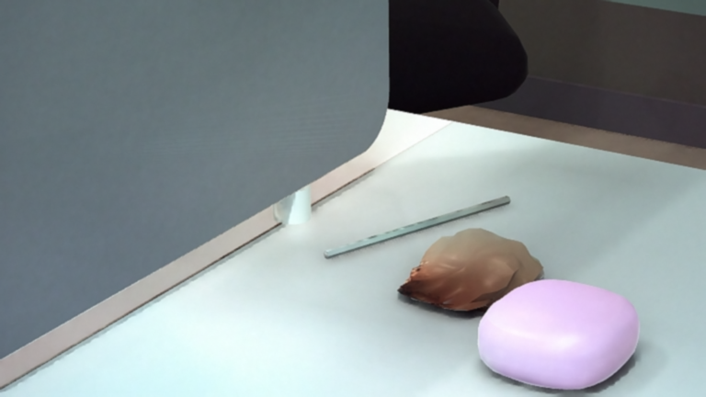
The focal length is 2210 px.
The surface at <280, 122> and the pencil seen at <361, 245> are 0.3 feet apart.
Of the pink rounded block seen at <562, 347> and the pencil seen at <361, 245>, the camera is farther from the pencil.
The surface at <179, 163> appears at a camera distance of 3.9 feet.
